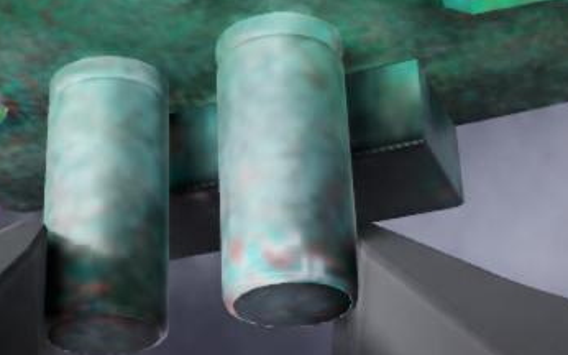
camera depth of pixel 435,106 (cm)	12.9
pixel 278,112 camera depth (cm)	11.4
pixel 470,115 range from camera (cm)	13.4
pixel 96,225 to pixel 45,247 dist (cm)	0.4
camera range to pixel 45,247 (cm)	11.5
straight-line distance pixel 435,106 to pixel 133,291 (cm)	3.2
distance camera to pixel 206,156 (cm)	12.8
